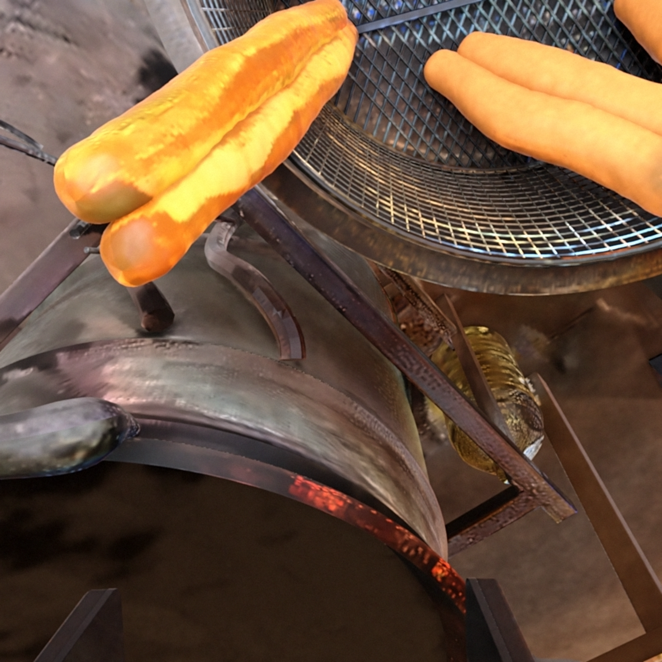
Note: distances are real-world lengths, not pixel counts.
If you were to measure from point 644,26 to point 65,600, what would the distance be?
63.8 centimetres

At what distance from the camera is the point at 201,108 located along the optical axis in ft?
0.80

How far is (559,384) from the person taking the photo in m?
1.42

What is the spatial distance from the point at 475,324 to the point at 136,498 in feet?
3.30

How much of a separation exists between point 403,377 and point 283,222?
0.34 metres

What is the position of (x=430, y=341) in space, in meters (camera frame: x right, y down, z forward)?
(0.194, 0.021, 1.206)

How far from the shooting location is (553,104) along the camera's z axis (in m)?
0.41

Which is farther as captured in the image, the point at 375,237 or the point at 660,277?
the point at 660,277

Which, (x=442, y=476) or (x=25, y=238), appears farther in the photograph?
(x=442, y=476)

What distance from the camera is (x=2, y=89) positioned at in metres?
1.14

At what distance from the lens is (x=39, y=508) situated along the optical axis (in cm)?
48.1

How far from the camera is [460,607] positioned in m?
0.46

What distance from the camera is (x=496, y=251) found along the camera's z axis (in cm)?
42.8

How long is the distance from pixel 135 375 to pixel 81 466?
0.18 m

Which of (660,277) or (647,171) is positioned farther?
(660,277)

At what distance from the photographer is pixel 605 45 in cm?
50.1

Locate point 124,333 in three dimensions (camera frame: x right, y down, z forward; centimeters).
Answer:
(-18.6, 0.2, 55.8)
